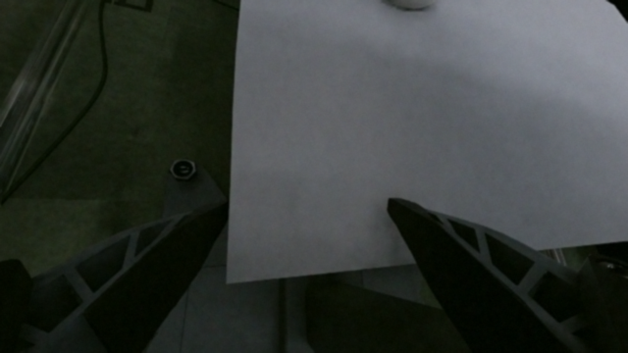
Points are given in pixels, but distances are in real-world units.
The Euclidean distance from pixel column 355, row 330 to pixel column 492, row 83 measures 12.7 inches.
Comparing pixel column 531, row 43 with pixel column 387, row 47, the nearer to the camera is pixel column 387, row 47.
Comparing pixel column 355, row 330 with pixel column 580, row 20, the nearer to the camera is pixel column 355, row 330.
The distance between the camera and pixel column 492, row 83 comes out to 8.0 inches.
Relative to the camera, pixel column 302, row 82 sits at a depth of 5.2 inches.
